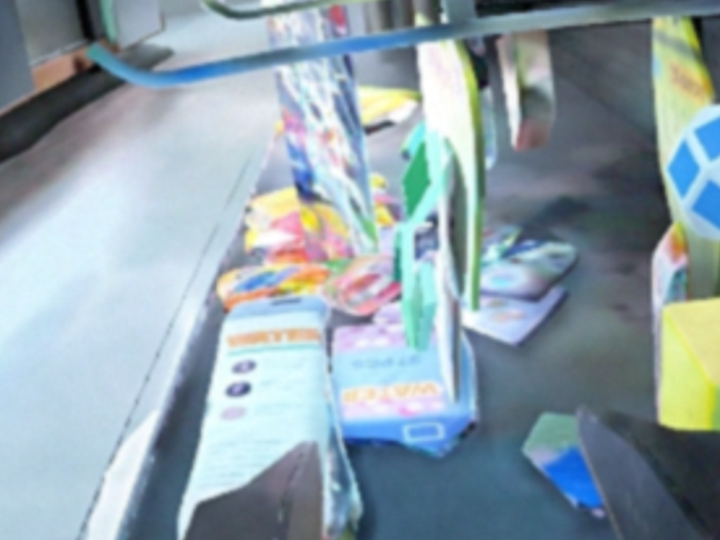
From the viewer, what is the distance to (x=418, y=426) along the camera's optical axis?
48.8 cm

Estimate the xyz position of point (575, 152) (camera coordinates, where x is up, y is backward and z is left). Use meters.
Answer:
(0.143, -1.010, -0.257)

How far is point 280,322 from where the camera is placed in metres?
0.61

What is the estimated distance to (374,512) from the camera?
0.43 meters

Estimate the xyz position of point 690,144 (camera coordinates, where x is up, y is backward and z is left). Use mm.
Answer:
(38, -242, -97)

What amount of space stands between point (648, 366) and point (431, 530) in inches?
7.88

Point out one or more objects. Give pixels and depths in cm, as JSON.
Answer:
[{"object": "multicoloured hanging pack", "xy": [358, 168], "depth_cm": 61.8}]

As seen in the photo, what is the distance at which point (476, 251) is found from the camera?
0.37 metres

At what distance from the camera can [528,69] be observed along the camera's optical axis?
67.9 cm

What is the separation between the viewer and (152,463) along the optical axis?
0.51 m

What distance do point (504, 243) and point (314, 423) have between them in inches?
11.13

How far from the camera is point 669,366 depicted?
0.855 ft

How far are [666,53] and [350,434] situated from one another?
0.890 ft

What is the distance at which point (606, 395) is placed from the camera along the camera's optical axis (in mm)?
504

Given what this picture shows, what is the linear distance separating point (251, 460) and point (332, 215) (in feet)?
0.76
